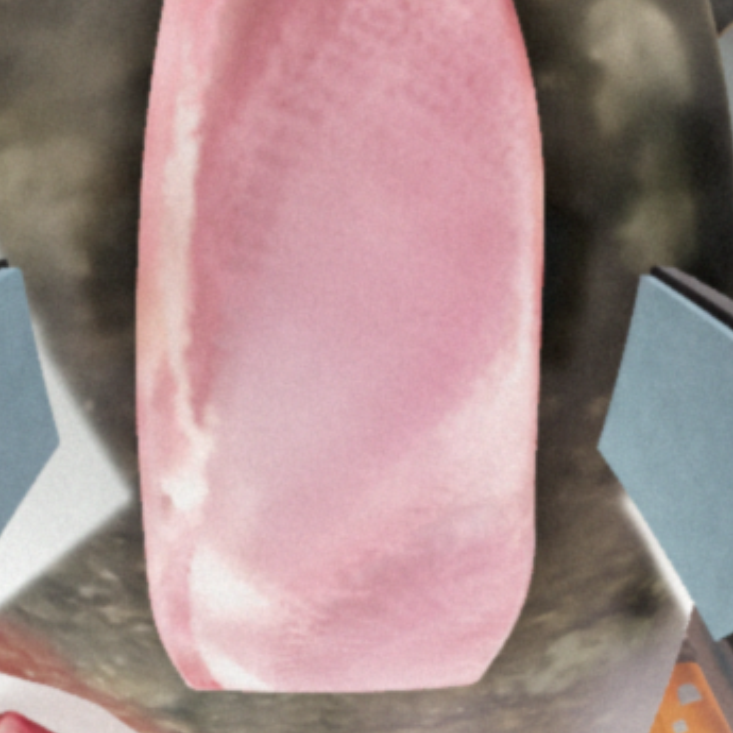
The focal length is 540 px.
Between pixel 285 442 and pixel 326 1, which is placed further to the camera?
pixel 285 442

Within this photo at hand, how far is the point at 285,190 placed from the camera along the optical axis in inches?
2.53

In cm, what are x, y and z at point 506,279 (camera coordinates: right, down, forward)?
(2.0, -1.2, 7.4)

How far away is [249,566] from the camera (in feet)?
0.31

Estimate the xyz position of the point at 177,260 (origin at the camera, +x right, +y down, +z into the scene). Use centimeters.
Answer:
(-2.5, -1.4, 6.7)

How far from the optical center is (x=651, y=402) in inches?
2.56

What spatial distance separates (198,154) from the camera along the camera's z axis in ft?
0.20

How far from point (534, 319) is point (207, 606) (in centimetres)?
8.3

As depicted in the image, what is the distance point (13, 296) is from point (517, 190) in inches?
2.68

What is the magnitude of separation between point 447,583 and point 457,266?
0.06 meters

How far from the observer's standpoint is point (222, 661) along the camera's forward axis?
0.11 m

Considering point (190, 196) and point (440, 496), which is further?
point (440, 496)

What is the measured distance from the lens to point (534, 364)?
0.08 m

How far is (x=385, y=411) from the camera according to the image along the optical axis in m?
0.08

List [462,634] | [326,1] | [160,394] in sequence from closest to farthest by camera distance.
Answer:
1. [326,1]
2. [160,394]
3. [462,634]

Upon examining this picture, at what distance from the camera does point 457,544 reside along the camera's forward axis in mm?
93

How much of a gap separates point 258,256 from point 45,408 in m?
0.04
